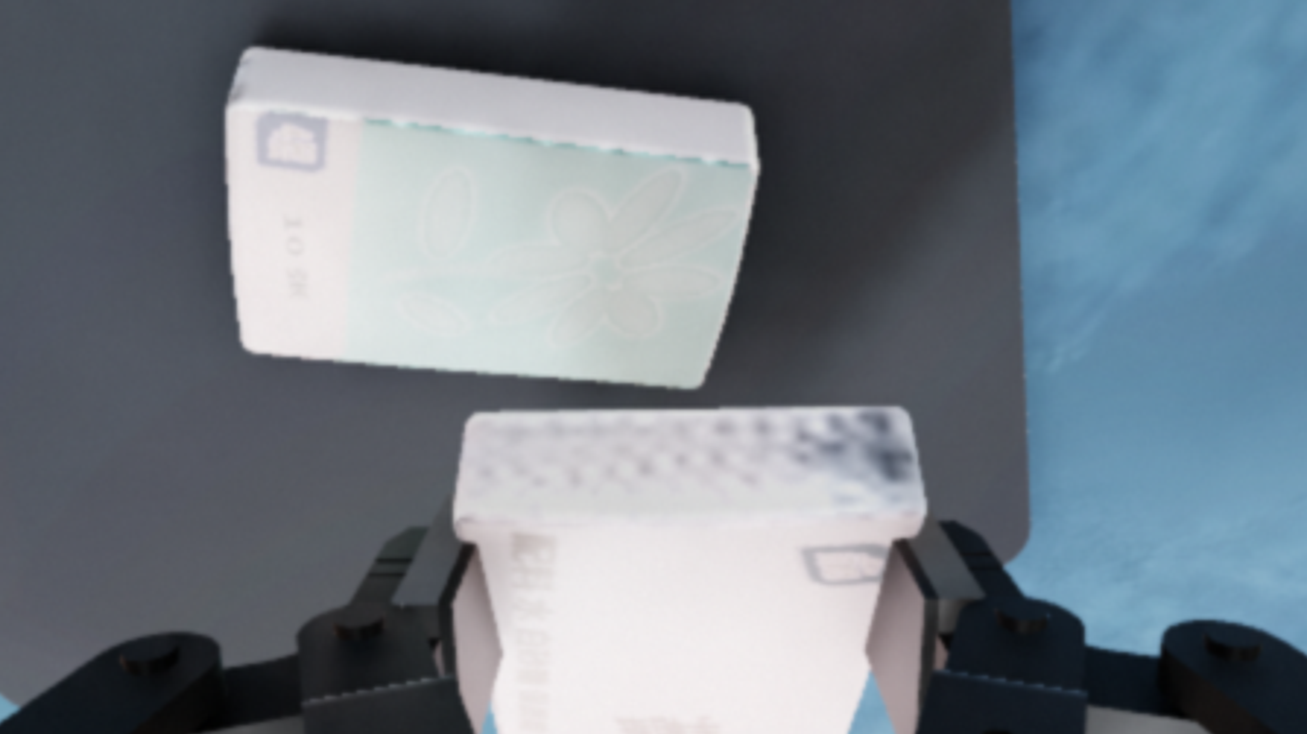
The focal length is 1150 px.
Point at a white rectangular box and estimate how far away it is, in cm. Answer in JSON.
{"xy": [723, 638], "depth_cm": 15.1}
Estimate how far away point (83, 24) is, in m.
0.177
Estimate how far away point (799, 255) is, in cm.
21.6
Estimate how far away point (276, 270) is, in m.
0.189
